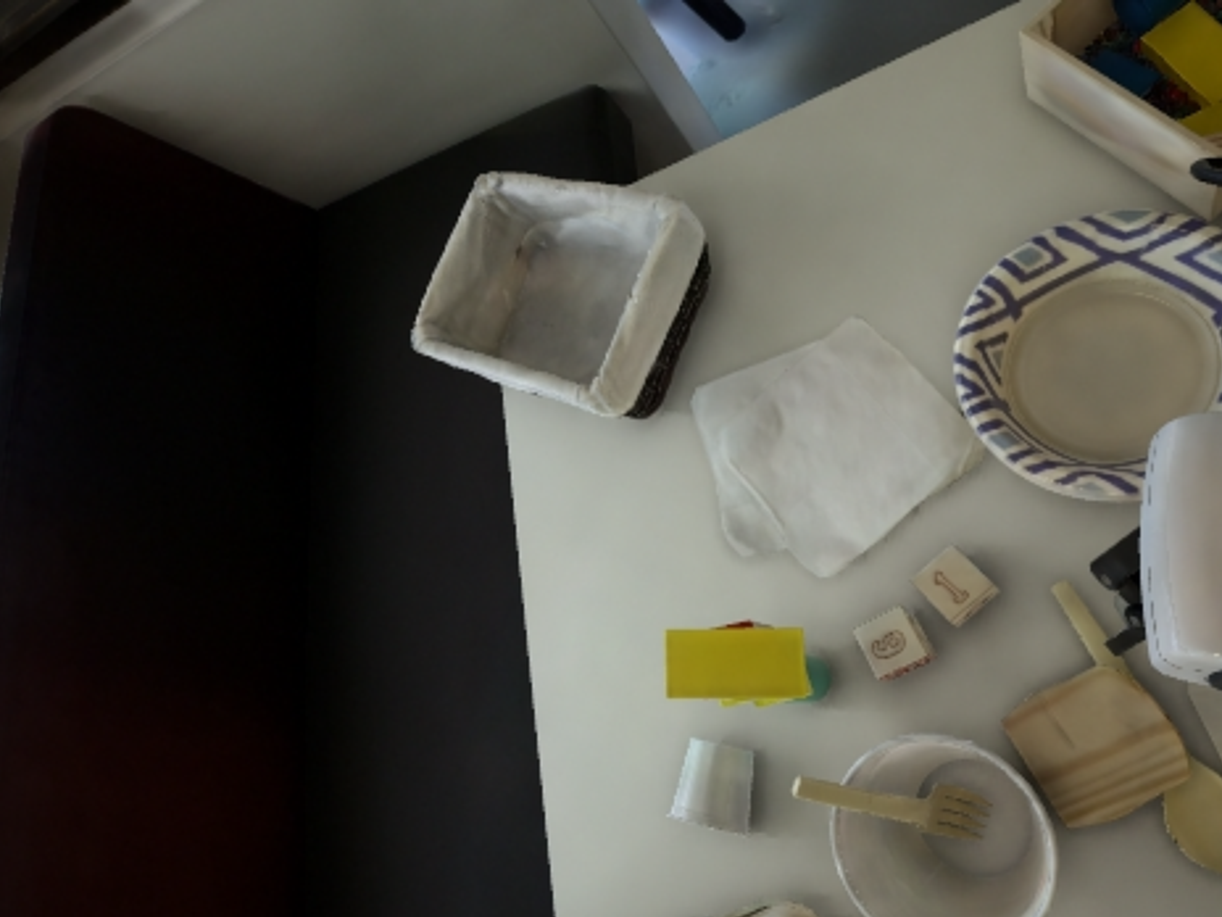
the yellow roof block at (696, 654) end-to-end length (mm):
60
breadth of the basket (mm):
186
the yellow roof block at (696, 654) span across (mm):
28
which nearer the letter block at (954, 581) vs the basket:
letter block
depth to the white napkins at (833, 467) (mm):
534
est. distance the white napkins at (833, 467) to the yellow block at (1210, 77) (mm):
282
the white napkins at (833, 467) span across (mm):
123
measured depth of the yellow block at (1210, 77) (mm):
459
